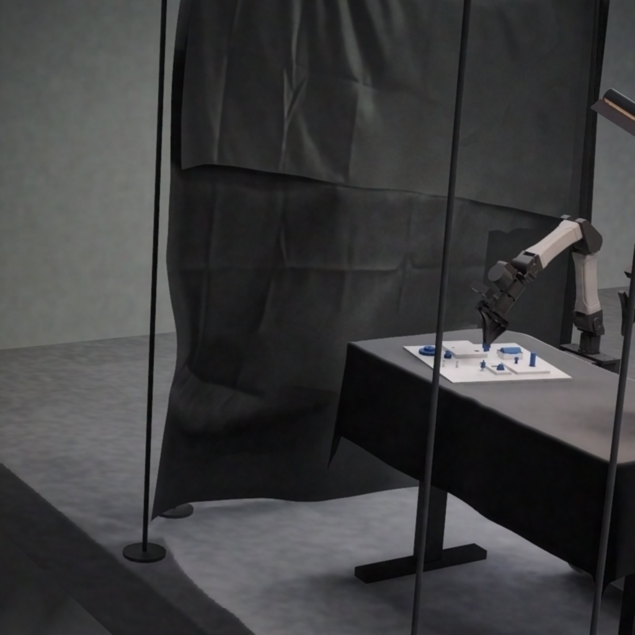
When pixel [387, 345] and pixel [585, 559] are compared by distance to the camera, the closer is pixel [585, 559].
From where the picture was taken, pixel [498, 559] is about 16 ft away.
The camera sees pixel [402, 395] at a depth of 14 ft.
From the lens, pixel [326, 615] is about 15 ft away.
From the viewpoint of this photo, pixel [481, 317] is 14 ft away.
Going straight from pixel [387, 345] to pixel [484, 556] covers 3 ft.
The 3D distance between pixel [402, 395] and pixel [326, 615] comes to 2 ft.
